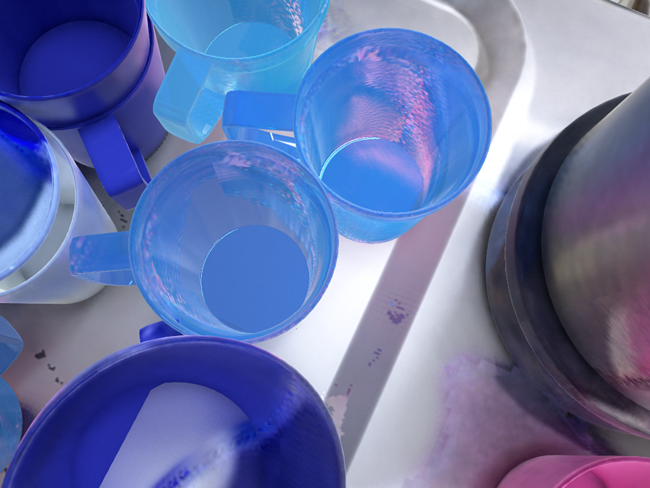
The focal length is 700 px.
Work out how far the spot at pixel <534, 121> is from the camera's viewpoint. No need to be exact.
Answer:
The camera is separated from the spot at pixel <534, 121> by 0.38 metres.
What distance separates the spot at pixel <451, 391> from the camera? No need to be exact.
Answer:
Seen from the camera, the spot at pixel <451, 391> lies at a depth of 0.35 metres.
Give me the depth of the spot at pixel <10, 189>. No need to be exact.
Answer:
From the lens, the spot at pixel <10, 189> is about 0.27 metres away.
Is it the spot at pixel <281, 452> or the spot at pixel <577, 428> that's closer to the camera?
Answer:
Of the spot at pixel <281, 452> and the spot at pixel <577, 428>, the camera is closer to the spot at pixel <281, 452>.
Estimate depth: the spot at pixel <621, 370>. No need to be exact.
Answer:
The scene depth at the spot at pixel <621, 370> is 0.26 metres.
